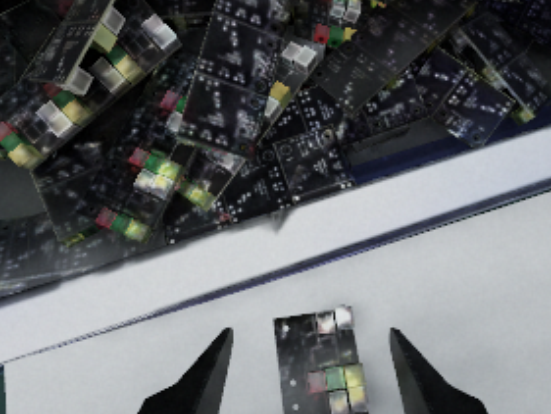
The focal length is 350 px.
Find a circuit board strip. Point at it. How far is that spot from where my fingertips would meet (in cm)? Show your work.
Where the fingertips would meet: pixel (311, 333), depth ≈ 11.6 cm
Circuit board strip: pixel (210, 104), depth ≈ 17.7 cm
Ahead = object depth − fingertip depth = 17.7 − 11.6 = 6.1 cm
Right of the fingertips ≈ -5.1 cm
Down from the fingertips ≈ -9.6 cm
Straight-line distance = √(ahead² + right² + down²) = √(6.1² + (-5.1)² + (-9.6)²) = 12.5 cm
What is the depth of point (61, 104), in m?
0.182
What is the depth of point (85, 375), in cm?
15.9
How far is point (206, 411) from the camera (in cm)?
8.6
